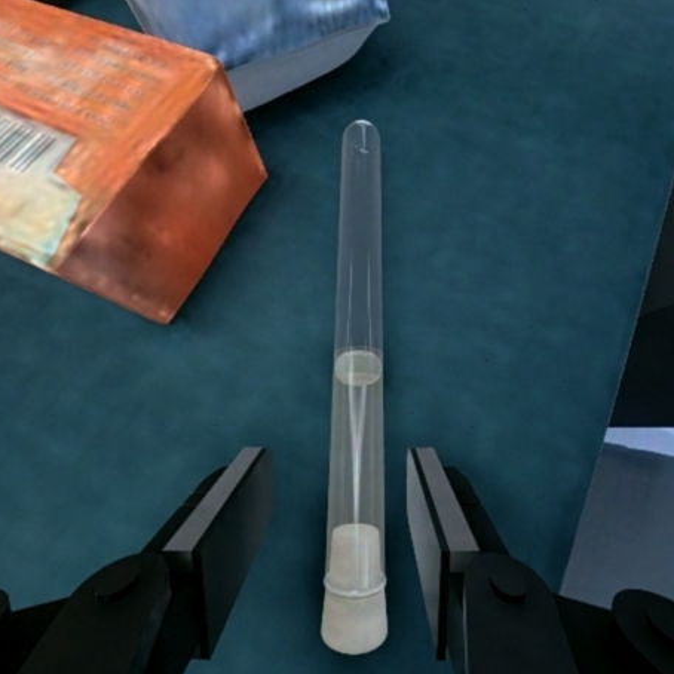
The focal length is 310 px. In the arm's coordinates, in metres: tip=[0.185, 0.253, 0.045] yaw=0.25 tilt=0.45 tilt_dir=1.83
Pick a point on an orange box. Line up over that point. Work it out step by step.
Orange box: pixel (51, 180)
Where the gripper would land: (342, 481)
Offset right in the picture: about -0.085 m
Offset up in the picture: about 0.086 m
Picture right, in the arm's axes = (cos(yaw), sin(yaw)) = (cos(0.25), sin(0.25)) = (0.969, 0.247)
Picture up, in the arm's axes = (-sin(yaw), cos(yaw)) = (-0.247, 0.969)
Move = offset right * picture right + offset up * picture up = -0.085 * (0.969, 0.247) + 0.086 * (-0.247, 0.969) = (-0.104, 0.062) m
Target = tip + move = (0.185, 0.253) + (-0.104, 0.062) = (0.081, 0.315) m
Distance to move = sqrt((-0.104)^2 + 0.062^2) = 0.121 m
Already lined up (within 0.02 m)? 0.121 >= 0.02, so no
